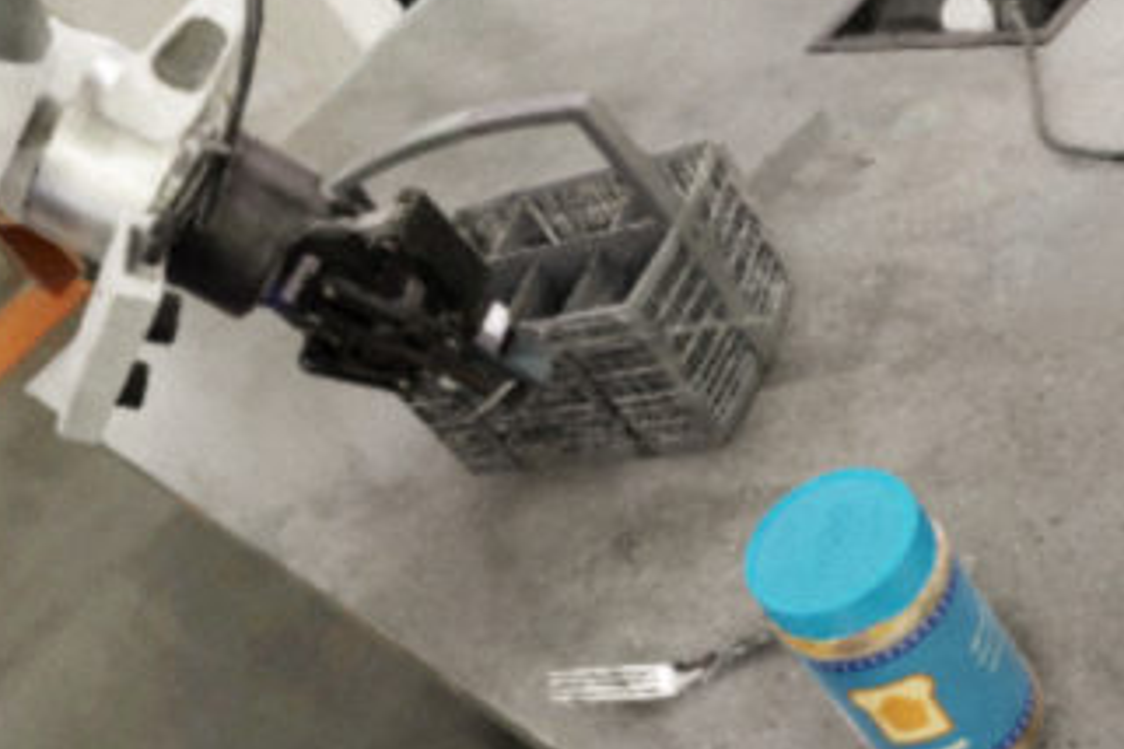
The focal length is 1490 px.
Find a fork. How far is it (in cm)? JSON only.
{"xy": [705, 666], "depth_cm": 73.3}
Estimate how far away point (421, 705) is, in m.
2.442
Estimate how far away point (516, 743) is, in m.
2.243
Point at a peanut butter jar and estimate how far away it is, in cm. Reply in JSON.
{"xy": [978, 705], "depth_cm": 57.3}
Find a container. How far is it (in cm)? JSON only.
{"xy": [831, 589], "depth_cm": 55.0}
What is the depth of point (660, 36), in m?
1.357
